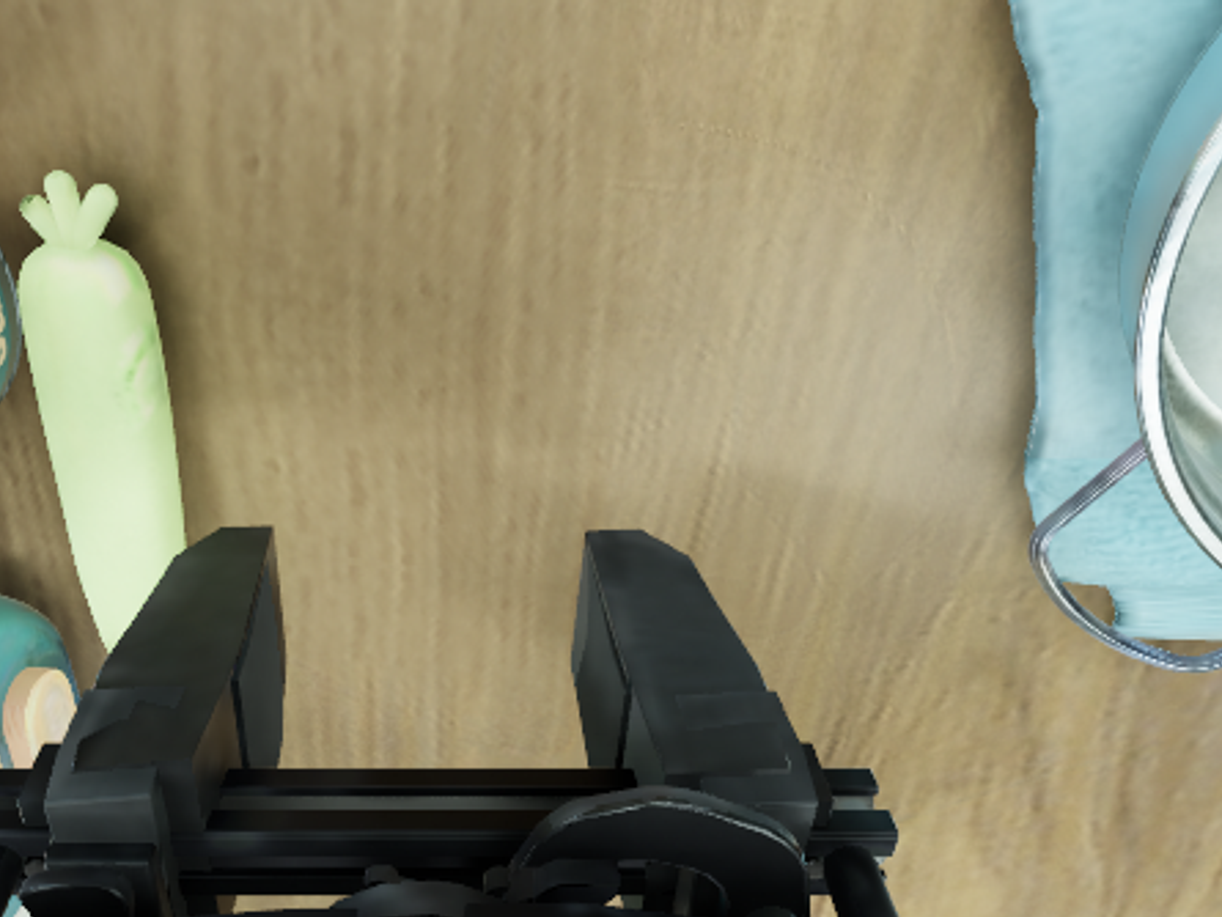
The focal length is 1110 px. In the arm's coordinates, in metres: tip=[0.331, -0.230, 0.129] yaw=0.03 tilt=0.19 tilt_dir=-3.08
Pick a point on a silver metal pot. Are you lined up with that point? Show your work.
Silver metal pot: at (1201, 278)
Spot straight below the gripper: (485, 455)
Offset right in the picture ≈ 0.099 m
Offset up in the picture ≈ 0.042 m
Picture right, in the arm's axes = (cos(yaw), sin(yaw)) = (cos(0.03), sin(0.03)) = (1.000, 0.030)
Picture up, in the arm's axes = (-sin(yaw), cos(yaw)) = (-0.030, 1.000)
Move = offset right * picture right + offset up * picture up = 0.099 * (1.000, 0.030) + 0.042 * (-0.030, 1.000) = (0.098, 0.045) m
Goal = tip + move = (0.331, -0.230) + (0.098, 0.045) = (0.429, -0.185) m
Distance to move = sqrt(0.098^2 + 0.045^2) = 0.108 m
Lined up (within 0.02 m)? 0.108 >= 0.02, so no
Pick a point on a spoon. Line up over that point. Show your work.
Spoon: at (100, 355)
Spot straight below the gripper: (485, 455)
Offset right in the picture ≈ -0.061 m
Offset up in the picture ≈ 0.022 m
Picture right, in the arm's axes = (cos(yaw), sin(yaw)) = (cos(0.03), sin(0.03)) = (1.000, 0.030)
Picture up, in the arm's axes = (-sin(yaw), cos(yaw)) = (-0.030, 1.000)
Move = offset right * picture right + offset up * picture up = -0.061 * (1.000, 0.030) + 0.022 * (-0.030, 1.000) = (-0.062, 0.020) m
Goal = tip + move = (0.331, -0.230) + (-0.062, 0.020) = (0.269, -0.210) m
Distance to move = sqrt((-0.062)^2 + 0.020^2) = 0.065 m
Lined up before the move (within 0.02 m)? 0.065 >= 0.02, so no
